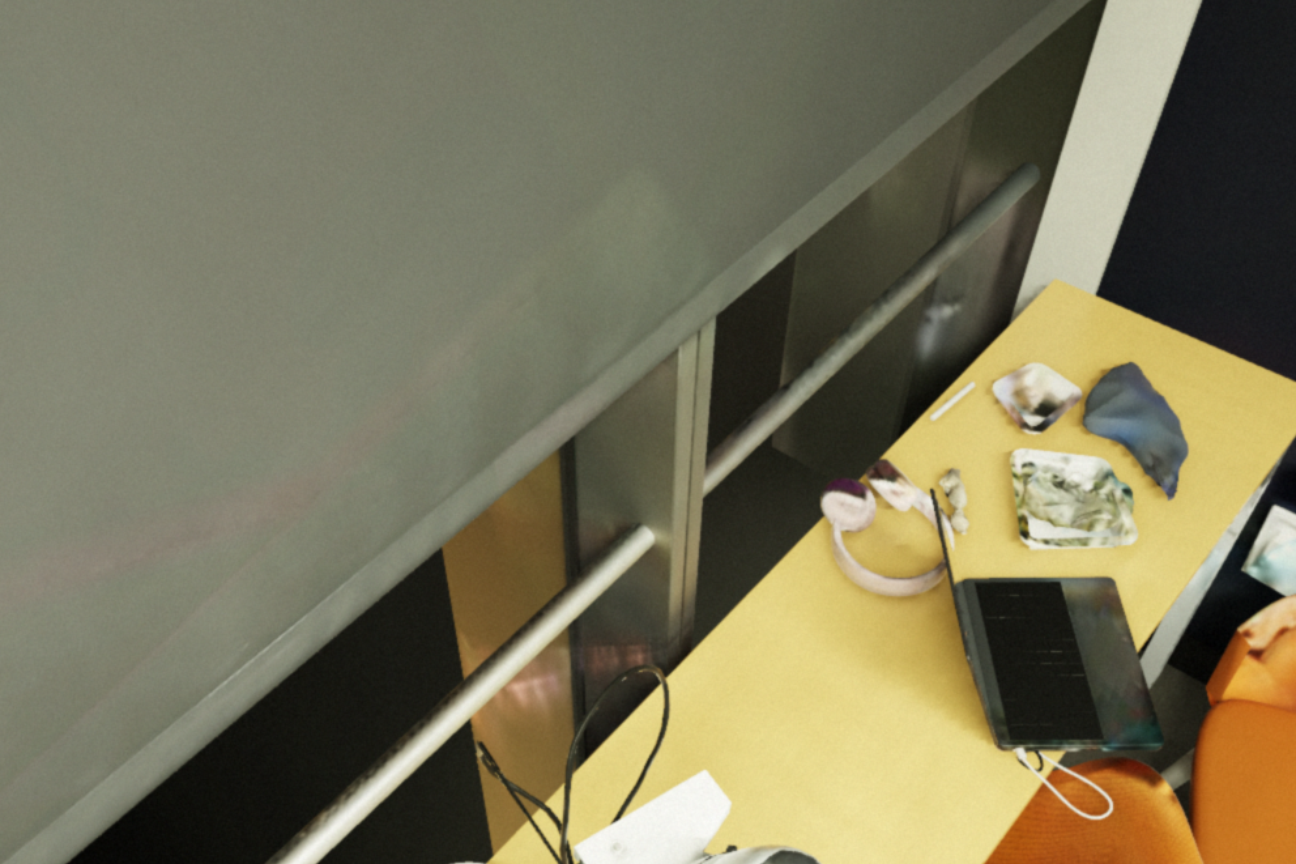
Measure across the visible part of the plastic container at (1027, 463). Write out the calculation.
True size ≈ 15.4 cm
Opposite edges: (1015, 499), (1123, 496)
Size in pixels = √((1123 - 1015)² + (499 - 496)²) = 108 px
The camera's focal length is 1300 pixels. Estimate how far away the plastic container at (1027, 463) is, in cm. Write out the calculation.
Distance from the camera = focal length × true size / size in pixels = 1300 × 15.4 / 108 = 185.4 cm
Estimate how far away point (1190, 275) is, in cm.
207.2
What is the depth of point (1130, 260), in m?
2.127
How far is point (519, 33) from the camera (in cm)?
94.2
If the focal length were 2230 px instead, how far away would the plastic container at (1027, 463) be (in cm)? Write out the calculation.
Distance from the camera = focal length × true size / size in pixels = 2230 × 15.4 / 108 = 318.0 cm
